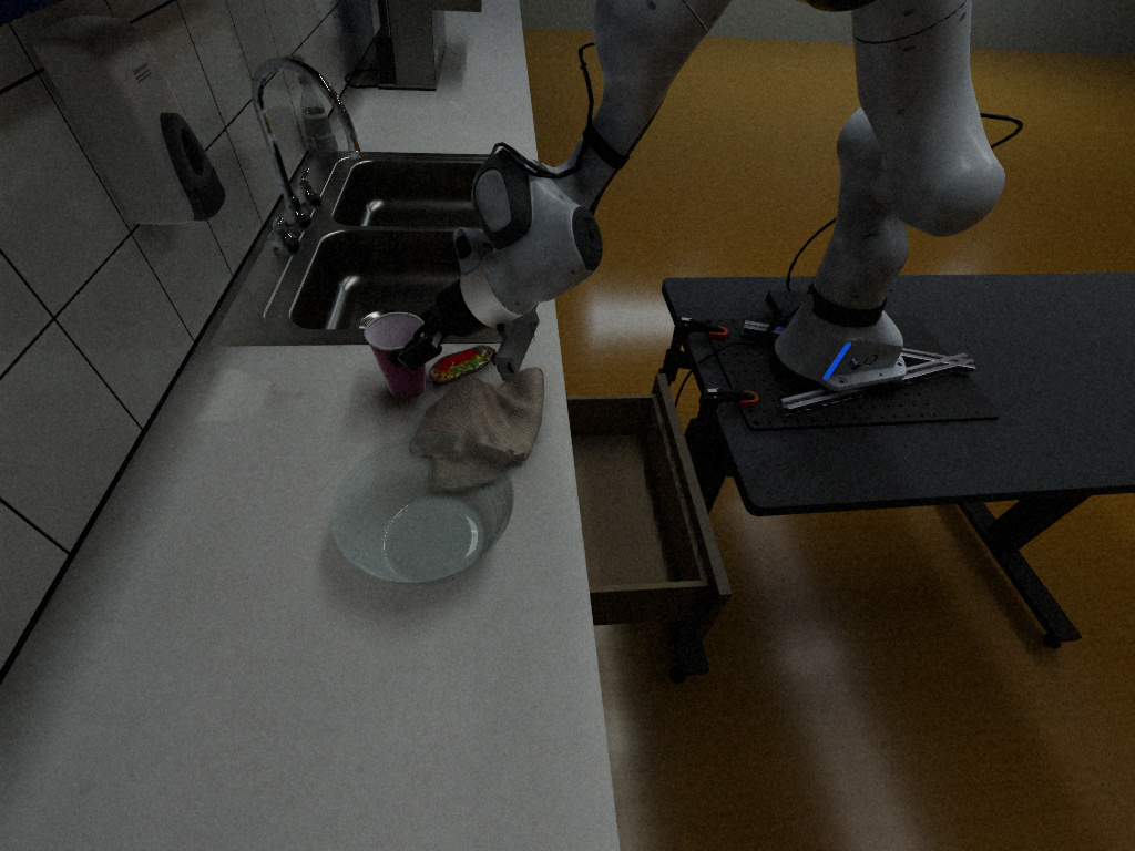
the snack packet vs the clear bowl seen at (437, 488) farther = The snack packet.
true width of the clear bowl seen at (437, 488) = 8 inches.
